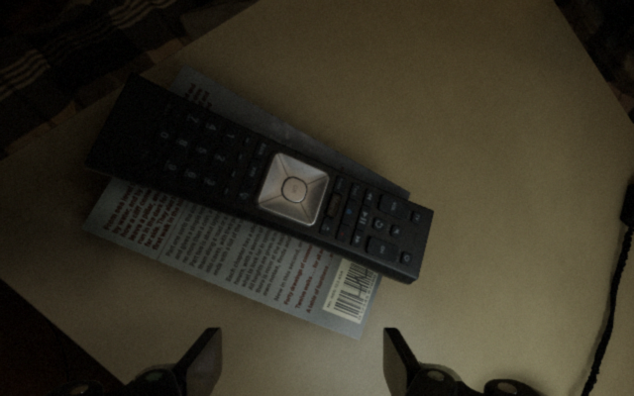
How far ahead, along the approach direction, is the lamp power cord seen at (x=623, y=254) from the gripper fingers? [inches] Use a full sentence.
The axial distance from the jaws to the lamp power cord seen at (x=623, y=254) is 7.6 in.
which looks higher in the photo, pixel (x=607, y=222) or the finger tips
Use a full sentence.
In the photo, pixel (x=607, y=222) appears higher than the finger tips.
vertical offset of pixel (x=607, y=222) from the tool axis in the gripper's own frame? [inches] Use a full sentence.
The TCP, moving up or down in the end effector's frame to center on pixel (x=607, y=222), needs to go 1.5 in up.
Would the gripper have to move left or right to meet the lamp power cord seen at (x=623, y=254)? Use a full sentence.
The lamp power cord seen at (x=623, y=254) lies to the gripper's right.
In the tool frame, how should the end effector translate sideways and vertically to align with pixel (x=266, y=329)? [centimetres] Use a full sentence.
The sideways and vertical offset from the gripper's axis to pixel (x=266, y=329) is 2.7 cm left and 2.1 cm down.
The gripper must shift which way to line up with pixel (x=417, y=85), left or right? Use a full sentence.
Horizontally, pixel (x=417, y=85) is offset from the gripper to the right.
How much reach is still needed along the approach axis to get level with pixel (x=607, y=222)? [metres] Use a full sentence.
In the gripper's forward direction, the gap from the tips to pixel (x=607, y=222) measures 0.204 m.
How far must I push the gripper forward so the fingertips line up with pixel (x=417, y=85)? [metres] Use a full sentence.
The approach depth from the fingertips to pixel (x=417, y=85) is about 0.131 m.
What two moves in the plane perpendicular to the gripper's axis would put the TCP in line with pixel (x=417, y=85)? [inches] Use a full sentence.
To center pixel (x=417, y=85) on the tool axis, the gripper moves 3.8 in right and 6.6 in up.
